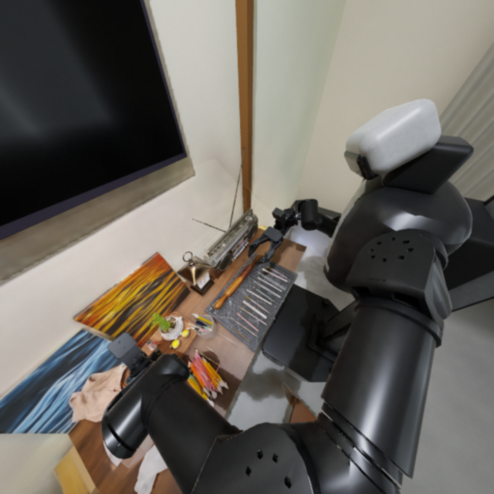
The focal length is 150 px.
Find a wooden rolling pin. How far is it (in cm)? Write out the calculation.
Location: (247, 272)
Edge pixels: (215, 308), (260, 254)
Span in pixels = √((260 − 215)² + (308 − 254)²) = 70 px
Actual span ≈ 39.3 cm
Depth = focal length × actual span ÷ span in pixels = 150 × 39.3 ÷ 70 = 84.2 cm
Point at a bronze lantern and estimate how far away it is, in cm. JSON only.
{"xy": [201, 285], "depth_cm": 78.8}
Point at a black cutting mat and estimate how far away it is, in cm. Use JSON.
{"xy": [238, 295], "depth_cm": 80.9}
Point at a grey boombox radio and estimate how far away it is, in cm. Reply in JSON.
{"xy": [244, 235], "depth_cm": 95.0}
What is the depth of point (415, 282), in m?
0.18
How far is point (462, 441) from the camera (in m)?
0.95
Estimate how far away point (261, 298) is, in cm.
79.0
